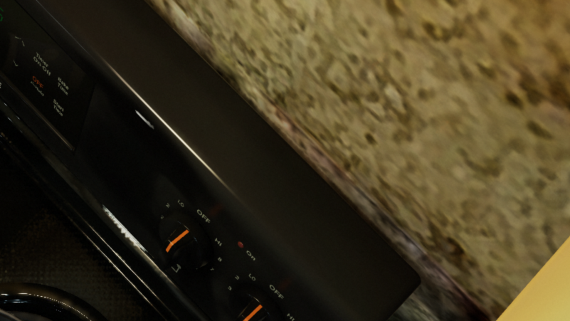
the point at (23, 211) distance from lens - 78.7 cm
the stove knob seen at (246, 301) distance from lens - 55.6 cm
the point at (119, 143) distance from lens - 57.7 cm
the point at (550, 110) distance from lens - 34.9 cm
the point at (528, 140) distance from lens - 37.5 cm
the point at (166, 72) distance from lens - 54.9 cm
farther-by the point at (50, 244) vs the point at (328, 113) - 27.2 cm
